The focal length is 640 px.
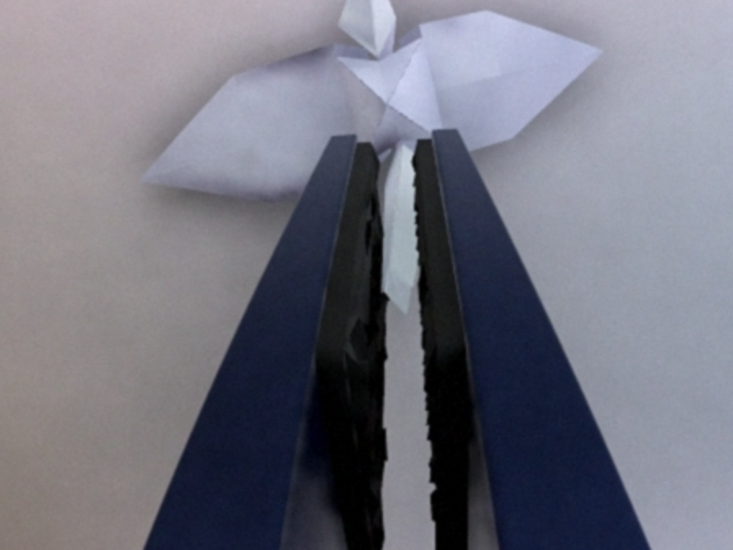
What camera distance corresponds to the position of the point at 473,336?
42mm

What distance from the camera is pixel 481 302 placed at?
4.6 centimetres

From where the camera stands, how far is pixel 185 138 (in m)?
0.11

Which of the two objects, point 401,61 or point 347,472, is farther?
point 401,61

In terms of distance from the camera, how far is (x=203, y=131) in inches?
4.24

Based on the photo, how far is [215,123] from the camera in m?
0.11

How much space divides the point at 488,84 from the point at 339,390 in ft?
0.23

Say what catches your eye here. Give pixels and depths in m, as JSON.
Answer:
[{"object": "paper crane", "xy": [239, 141], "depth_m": 0.106}]

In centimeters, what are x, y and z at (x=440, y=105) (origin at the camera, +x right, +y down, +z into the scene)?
(1.2, -2.7, 9.9)

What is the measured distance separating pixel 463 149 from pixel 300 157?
0.04 m

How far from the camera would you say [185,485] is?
0.105 ft

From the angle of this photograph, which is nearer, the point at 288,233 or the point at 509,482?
the point at 509,482

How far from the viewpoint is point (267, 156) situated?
0.347 feet

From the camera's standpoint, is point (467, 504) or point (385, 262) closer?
point (467, 504)

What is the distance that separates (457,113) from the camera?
99mm

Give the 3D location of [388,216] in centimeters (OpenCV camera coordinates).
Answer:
(0.3, -0.8, 9.1)

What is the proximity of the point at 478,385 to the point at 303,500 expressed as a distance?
1.2 centimetres
